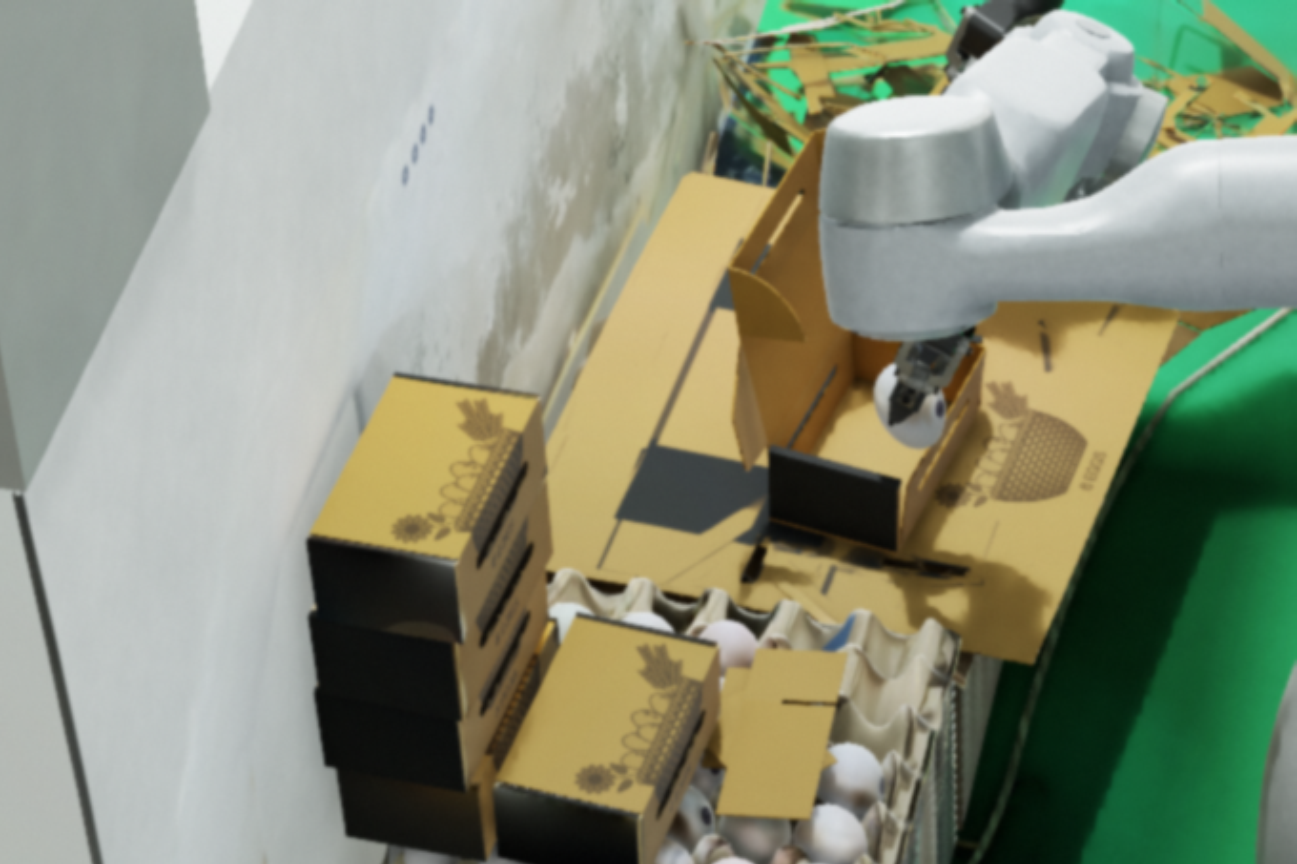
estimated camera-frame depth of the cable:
3.4 m
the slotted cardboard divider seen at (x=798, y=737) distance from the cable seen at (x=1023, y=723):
0.4 m
